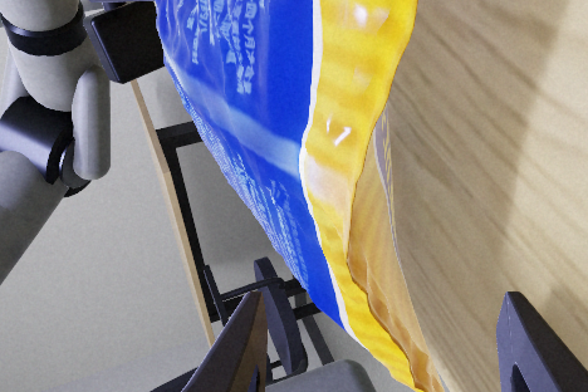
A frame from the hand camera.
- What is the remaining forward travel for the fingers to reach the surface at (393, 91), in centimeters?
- Approximately 7.8 cm
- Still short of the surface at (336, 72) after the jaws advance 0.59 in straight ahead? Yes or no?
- Yes
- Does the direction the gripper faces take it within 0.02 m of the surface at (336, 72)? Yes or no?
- No
